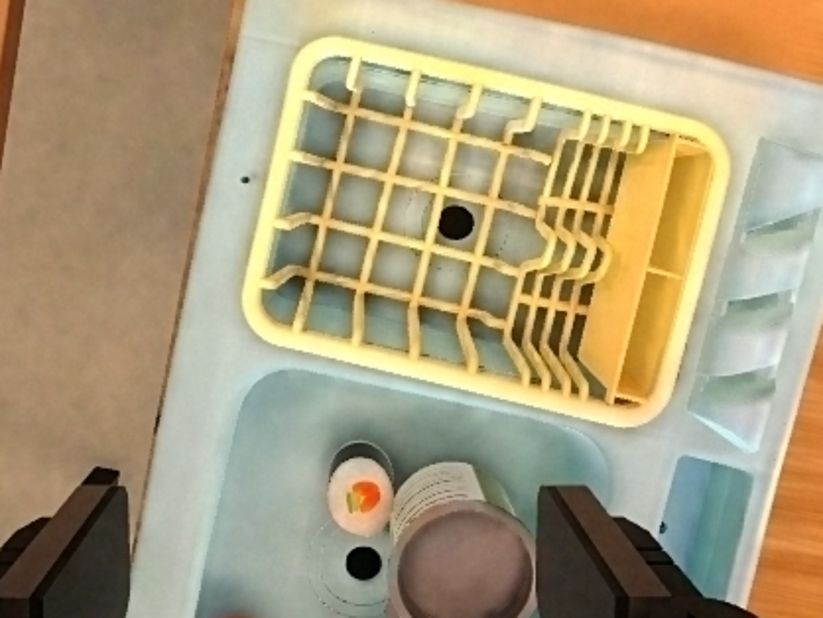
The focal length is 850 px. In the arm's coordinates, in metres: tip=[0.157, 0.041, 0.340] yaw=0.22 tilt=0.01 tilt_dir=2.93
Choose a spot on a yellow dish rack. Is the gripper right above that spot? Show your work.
Yellow dish rack: at (650, 268)
Where the gripper would land: (347, 287)
Offset right in the image: about 0.126 m
Offset up in the image: about 0.017 m
Image right, in the arm's axes = (cos(yaw), sin(yaw)) = (cos(0.22), sin(0.22)) = (0.976, 0.218)
Image up, in the arm's axes = (-sin(yaw), cos(yaw)) = (-0.218, 0.976)
Move = offset right * image right + offset up * image up = 0.126 * (0.976, 0.218) + 0.017 * (-0.218, 0.976) = (0.119, 0.044) m
Goal = tip + move = (0.157, 0.041) + (0.119, 0.044) = (0.276, 0.085) m
Distance to move = sqrt(0.119^2 + 0.044^2) = 0.127 m
Lined up (within 0.02 m)? 0.127 >= 0.02, so no
